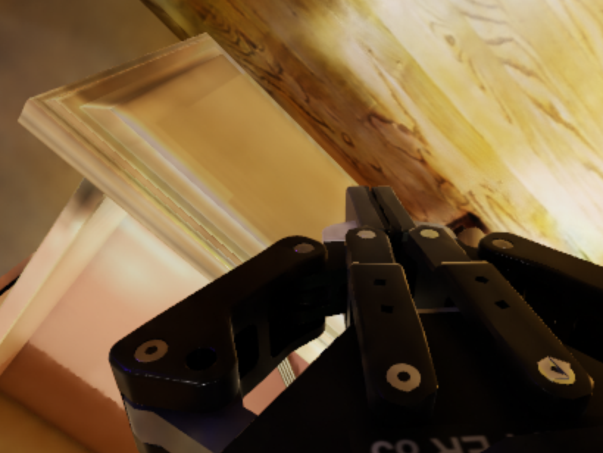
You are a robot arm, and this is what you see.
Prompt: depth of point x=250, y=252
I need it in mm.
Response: 188 mm

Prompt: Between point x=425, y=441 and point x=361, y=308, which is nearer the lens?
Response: point x=425, y=441

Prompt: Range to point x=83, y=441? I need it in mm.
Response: 557 mm

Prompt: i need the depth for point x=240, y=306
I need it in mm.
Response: 95 mm

